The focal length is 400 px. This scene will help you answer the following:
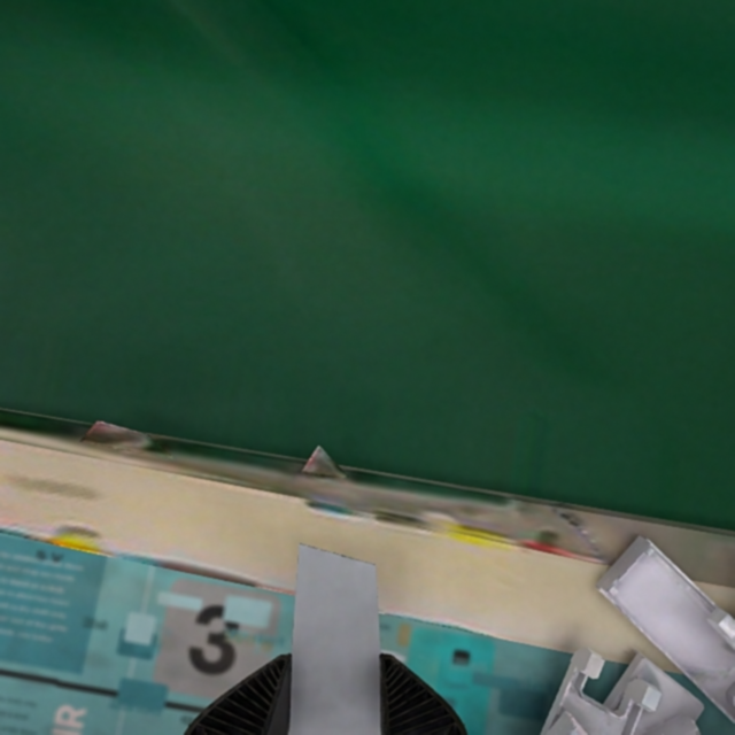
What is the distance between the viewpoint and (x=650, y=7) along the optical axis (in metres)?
0.268

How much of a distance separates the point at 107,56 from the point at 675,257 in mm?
394

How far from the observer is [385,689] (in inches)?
5.31

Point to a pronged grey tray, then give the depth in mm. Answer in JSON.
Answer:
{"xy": [574, 680], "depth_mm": 197}

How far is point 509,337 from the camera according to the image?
248 mm

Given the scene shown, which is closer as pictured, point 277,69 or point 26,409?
point 26,409

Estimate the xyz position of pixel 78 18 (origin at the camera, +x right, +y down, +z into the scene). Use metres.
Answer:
(-0.194, -0.234, 0.267)

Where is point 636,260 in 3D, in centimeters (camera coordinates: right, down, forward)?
(17.1, -6.8, 25.2)

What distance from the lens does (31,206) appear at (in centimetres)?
25.5

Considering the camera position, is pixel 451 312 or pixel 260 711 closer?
pixel 260 711

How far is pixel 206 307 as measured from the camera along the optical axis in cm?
24.9

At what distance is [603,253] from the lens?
253mm

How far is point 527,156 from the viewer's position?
258 millimetres

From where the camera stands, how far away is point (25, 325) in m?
0.248

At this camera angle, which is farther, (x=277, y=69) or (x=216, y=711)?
(x=277, y=69)

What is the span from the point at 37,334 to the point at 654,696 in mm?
389

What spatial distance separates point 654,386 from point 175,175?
33.1 centimetres

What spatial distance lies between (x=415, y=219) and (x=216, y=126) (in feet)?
0.472
